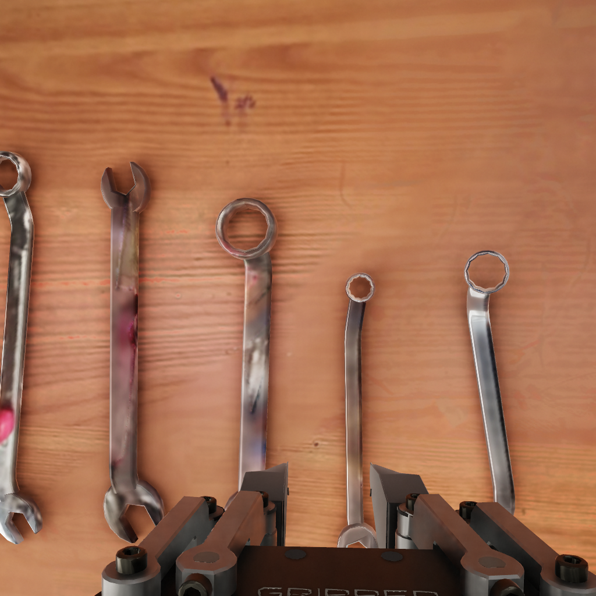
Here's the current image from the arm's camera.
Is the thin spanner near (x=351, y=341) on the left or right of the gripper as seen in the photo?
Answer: Right
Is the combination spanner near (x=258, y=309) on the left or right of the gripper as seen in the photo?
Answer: Left
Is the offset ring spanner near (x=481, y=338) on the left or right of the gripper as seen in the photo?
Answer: Right
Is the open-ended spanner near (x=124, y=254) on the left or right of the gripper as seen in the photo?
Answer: Left
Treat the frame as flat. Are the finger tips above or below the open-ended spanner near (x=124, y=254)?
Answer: Below
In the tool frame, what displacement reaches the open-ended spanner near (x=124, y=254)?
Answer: 9.6 cm to the left, 7.8 cm up and 8.4 cm forward
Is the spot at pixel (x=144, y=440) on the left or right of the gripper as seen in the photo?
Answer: Left
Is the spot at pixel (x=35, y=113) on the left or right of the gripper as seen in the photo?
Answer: Left
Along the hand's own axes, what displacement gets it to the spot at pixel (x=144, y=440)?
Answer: 8.9 cm to the left, 1.6 cm down and 9.1 cm forward
